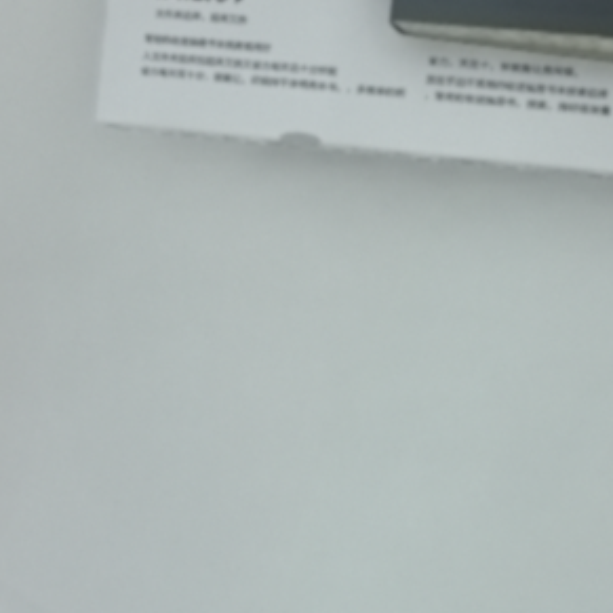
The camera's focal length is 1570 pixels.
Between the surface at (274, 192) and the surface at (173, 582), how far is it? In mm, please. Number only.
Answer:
99
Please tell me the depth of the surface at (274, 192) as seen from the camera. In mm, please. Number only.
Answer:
383
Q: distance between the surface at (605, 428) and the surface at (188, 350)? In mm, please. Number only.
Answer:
105
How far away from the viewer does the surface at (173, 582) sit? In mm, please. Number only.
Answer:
391
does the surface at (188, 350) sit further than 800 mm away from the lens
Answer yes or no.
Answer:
no
